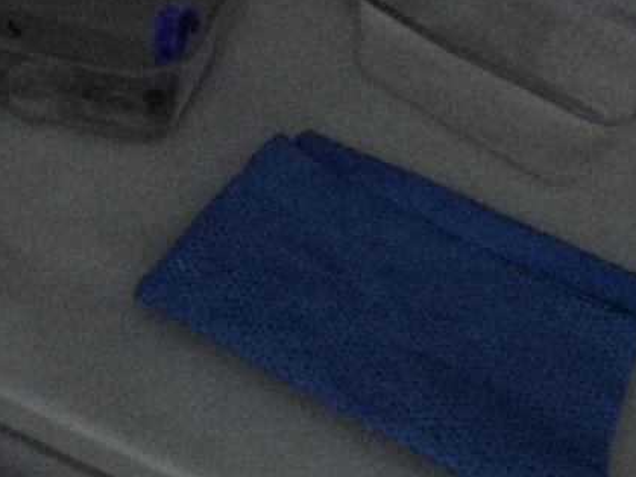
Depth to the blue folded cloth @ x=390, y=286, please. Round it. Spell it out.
Twenty-eight centimetres
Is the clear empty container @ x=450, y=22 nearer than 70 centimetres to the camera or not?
Yes
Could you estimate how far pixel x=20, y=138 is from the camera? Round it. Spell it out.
Thirty-three centimetres
